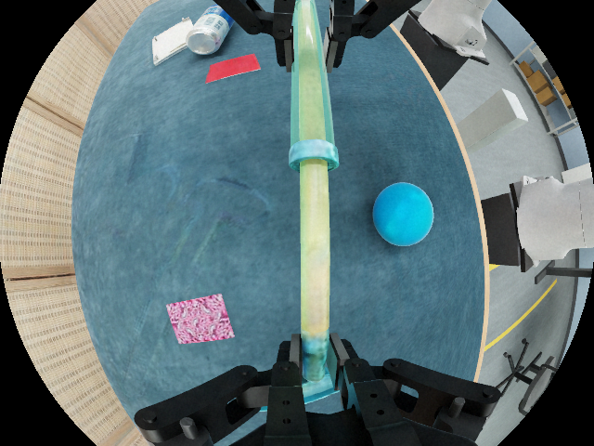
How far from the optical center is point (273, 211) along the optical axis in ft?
0.747

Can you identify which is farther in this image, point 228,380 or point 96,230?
point 96,230

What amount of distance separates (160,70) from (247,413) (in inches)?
19.16

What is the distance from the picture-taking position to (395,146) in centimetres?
23.5

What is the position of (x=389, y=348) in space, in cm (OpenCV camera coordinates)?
(11.8, 16.0, 21.1)

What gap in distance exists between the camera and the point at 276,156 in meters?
0.234

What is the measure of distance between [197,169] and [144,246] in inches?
5.04

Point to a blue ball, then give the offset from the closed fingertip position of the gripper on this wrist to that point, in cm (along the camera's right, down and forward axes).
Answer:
(406,227), offset (8.7, -7.8, 5.1)

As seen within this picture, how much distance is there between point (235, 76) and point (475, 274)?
46.6 cm

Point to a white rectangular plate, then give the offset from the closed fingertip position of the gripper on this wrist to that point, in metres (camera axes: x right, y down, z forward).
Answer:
(174, 44), offset (-0.262, -0.449, 0.141)

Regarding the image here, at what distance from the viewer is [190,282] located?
220 millimetres

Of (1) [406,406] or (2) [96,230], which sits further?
(2) [96,230]

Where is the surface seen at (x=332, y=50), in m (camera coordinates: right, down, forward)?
(0.026, -0.126, 0.112)

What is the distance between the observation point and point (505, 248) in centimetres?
25.5

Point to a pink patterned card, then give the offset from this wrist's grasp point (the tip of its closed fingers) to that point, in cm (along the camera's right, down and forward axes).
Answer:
(201, 321), offset (-12.8, 3.8, 9.9)

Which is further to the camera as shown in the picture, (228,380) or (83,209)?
(83,209)

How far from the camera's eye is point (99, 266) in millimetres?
221

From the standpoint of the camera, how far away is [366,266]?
8.72 inches

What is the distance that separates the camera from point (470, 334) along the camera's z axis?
209 mm

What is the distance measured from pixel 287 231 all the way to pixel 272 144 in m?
0.106
